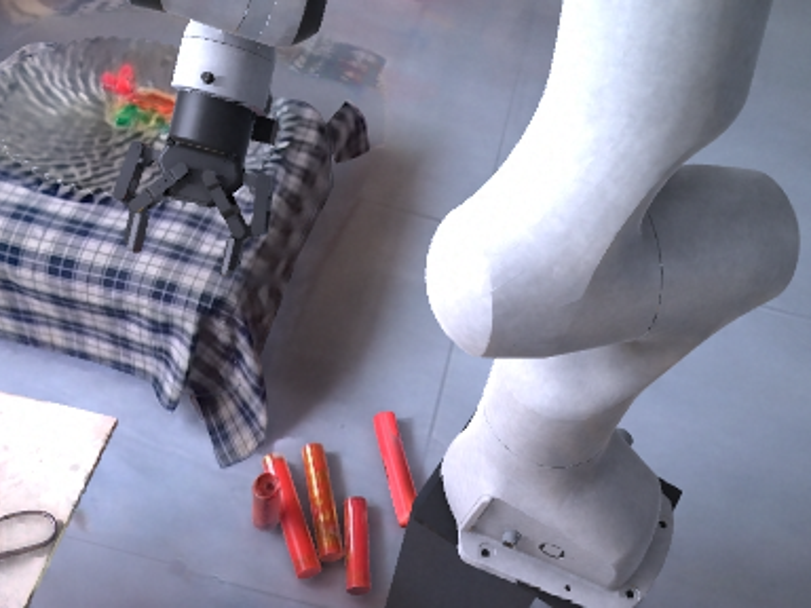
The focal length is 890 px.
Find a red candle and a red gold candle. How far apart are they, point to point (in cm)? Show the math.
Red candle: pixel (288, 518), depth ≈ 130.1 cm
Red gold candle: pixel (322, 497), depth ≈ 132.9 cm
Gap across the image ≈ 5.2 cm
Depth gap = 132.9 - 130.1 = 2.8 cm
Distance = sqrt(gap across the image^2 + depth gap^2) = sqrt(5.2^2 + 2.8^2) = 5.9 cm
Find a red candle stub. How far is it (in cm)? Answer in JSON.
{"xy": [267, 497], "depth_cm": 124.5}
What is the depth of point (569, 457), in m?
0.69
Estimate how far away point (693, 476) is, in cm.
149.0
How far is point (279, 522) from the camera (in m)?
1.33
